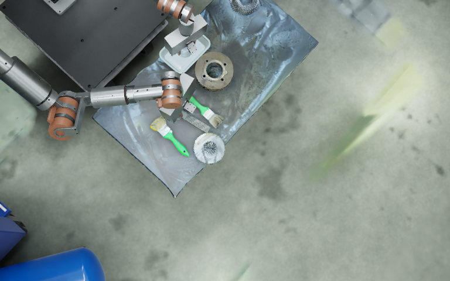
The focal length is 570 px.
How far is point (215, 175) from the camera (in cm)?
268.0
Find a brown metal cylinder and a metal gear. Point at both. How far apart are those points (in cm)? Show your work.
Brown metal cylinder: pixel (225, 74), depth: about 192.7 cm
Metal gear: pixel (239, 4), depth: about 206.5 cm
Gap across the image: about 27.3 cm
Depth gap = 206.5 - 192.7 = 13.8 cm
Distance = sqrt(gap across the image^2 + depth gap^2) = sqrt(27.3^2 + 13.8^2) = 30.6 cm
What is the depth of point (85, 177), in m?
2.625
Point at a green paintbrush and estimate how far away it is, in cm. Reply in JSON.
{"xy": [212, 120], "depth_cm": 199.7}
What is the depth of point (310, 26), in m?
2.858
